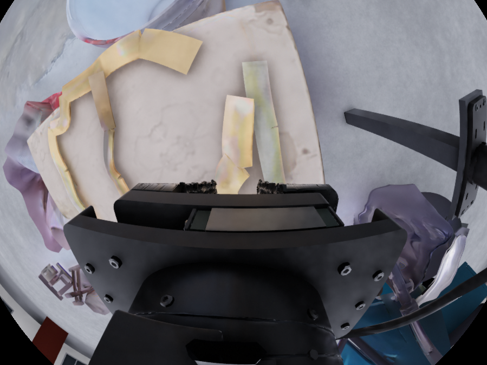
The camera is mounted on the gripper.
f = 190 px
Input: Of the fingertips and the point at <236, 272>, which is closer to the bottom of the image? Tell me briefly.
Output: The point at <236, 272> is closer to the bottom edge than the fingertips.
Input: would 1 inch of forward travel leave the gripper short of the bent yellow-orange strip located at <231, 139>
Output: No
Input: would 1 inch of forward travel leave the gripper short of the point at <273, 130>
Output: No
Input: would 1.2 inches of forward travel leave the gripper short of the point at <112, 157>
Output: No
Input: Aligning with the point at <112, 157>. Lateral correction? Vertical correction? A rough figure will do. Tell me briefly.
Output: About 5 inches left and 1 inch up.
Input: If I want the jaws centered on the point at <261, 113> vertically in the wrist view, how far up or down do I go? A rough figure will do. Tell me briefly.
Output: Around 2 inches up, I think.
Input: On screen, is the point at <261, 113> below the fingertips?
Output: No.
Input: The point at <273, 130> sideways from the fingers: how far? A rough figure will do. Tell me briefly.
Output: Close to 1 inch right.
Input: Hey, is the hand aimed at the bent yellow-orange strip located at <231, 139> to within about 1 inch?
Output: No
